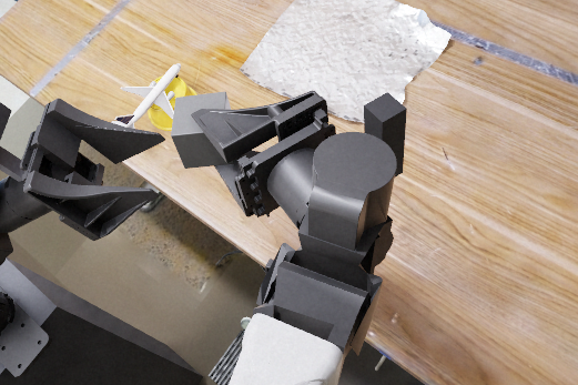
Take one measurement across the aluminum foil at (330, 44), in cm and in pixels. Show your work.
Physical span ≈ 25.1 cm
Opposite edges: (275, 23), (414, 76)
Apparent span = √((414 - 275)² + (76 - 23)²) = 149 px
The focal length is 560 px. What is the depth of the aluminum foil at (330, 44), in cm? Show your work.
Distance = focal length × physical span / apparent span = 560 × 25.1 / 149 = 94.3 cm
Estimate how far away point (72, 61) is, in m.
1.040
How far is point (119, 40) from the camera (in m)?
1.038
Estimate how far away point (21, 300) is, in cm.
83.9
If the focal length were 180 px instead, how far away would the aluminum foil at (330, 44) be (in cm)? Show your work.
Distance = focal length × physical span / apparent span = 180 × 25.1 / 149 = 30.3 cm
